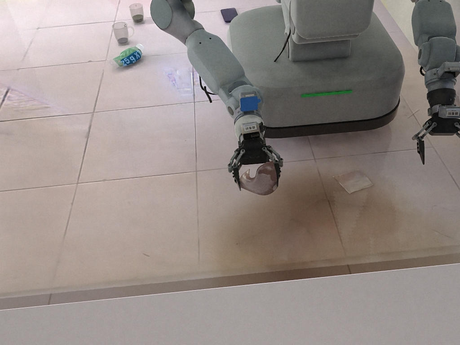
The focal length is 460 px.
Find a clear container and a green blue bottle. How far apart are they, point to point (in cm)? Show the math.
Clear container: at (122, 28), depth ~ 215.0 cm
Green blue bottle: at (124, 59), depth ~ 204.8 cm
Difference in the image plane ~ 17.4 cm
Depth difference = 215.0 - 204.8 = 10.2 cm
Distance = sqrt(difference in the image plane**2 + depth difference**2) = sqrt(17.4**2 + 10.2**2) = 20.2 cm
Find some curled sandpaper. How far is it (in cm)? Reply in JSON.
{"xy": [256, 186], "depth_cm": 103.3}
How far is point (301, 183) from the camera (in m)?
1.47
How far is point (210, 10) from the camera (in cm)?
242.2
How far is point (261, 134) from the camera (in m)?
1.13
